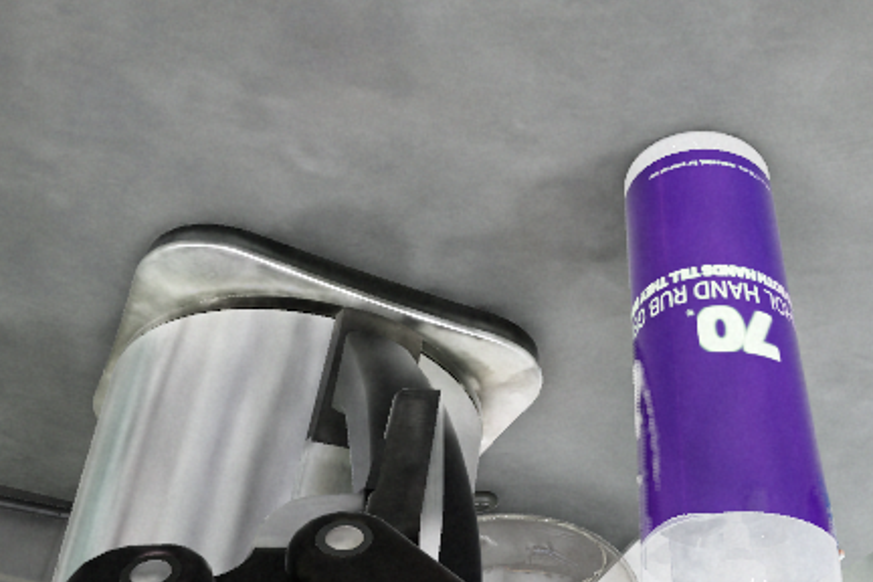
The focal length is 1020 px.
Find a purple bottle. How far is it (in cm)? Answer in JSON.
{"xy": [726, 350], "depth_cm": 26.6}
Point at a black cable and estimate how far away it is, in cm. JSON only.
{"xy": [7, 504], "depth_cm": 52.3}
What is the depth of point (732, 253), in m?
0.289
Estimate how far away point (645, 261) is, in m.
0.302
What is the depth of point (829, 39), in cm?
30.0
